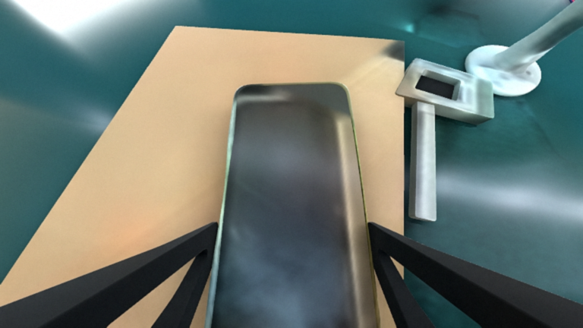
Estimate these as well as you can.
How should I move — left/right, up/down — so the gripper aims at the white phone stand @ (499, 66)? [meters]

right 0.204; up 0.108

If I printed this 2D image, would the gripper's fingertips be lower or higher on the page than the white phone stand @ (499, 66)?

lower

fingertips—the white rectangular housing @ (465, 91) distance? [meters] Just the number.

0.202

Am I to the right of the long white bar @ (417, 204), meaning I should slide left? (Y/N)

N

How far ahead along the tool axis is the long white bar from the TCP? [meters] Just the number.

0.030

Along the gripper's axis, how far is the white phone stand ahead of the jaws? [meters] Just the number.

0.106

